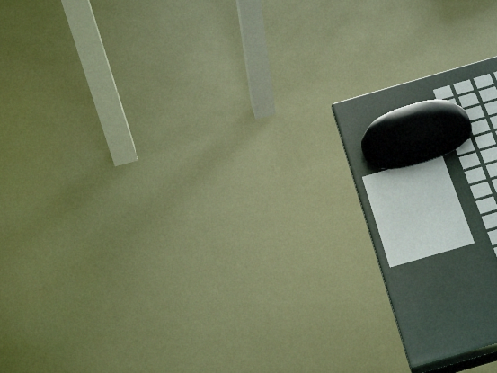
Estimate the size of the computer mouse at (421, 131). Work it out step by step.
True span: about 9.4 cm
Endpoints: (362, 152), (468, 116)
Span in the image = sqrt((468 - 362)^2 + (152 - 116)^2) = 112 px
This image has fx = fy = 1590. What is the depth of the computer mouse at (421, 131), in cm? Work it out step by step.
Depth = focal length * true span / span in the image = 1590 * 9.4 / 112 = 133.4 cm
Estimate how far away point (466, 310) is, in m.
1.22
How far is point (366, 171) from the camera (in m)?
1.35
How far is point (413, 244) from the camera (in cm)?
127.7
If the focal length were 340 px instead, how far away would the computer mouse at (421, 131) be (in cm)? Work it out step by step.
Depth = focal length * true span / span in the image = 340 * 9.4 / 112 = 28.5 cm
